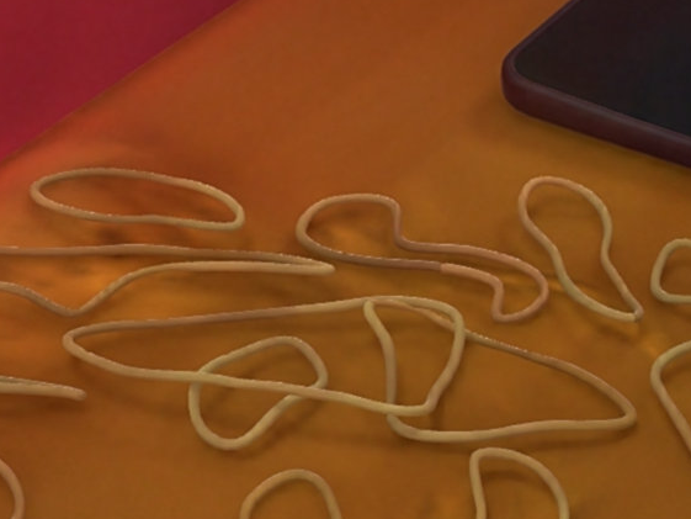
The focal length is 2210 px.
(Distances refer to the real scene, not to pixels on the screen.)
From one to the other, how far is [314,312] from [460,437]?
4.3 cm

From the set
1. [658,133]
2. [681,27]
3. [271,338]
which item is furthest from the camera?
[681,27]

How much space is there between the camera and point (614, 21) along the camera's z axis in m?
0.475

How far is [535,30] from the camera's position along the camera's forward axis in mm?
471

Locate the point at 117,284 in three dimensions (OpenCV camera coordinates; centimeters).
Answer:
(-4.3, 0.5, 41.2)

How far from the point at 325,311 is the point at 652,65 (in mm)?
102

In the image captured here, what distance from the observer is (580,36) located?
47.0 centimetres

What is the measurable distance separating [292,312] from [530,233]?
51 millimetres

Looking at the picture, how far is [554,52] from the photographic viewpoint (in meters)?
0.465

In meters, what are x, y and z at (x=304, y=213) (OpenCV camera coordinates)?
(-0.008, -0.009, 0.429)

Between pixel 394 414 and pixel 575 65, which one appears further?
pixel 575 65

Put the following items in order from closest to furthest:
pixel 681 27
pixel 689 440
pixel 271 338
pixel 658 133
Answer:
pixel 689 440, pixel 271 338, pixel 658 133, pixel 681 27

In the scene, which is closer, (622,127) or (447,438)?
(447,438)

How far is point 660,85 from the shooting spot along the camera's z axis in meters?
0.455

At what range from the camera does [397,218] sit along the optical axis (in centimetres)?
42.7

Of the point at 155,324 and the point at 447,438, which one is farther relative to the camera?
the point at 155,324

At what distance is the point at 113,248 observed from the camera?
0.423m

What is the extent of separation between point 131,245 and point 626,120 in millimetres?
102

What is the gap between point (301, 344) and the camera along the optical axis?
39.5cm

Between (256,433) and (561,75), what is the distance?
12.3 cm

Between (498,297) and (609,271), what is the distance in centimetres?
2.2

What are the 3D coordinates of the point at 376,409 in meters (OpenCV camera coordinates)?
(0.005, 0.025, 0.372)

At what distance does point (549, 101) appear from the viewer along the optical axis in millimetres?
452
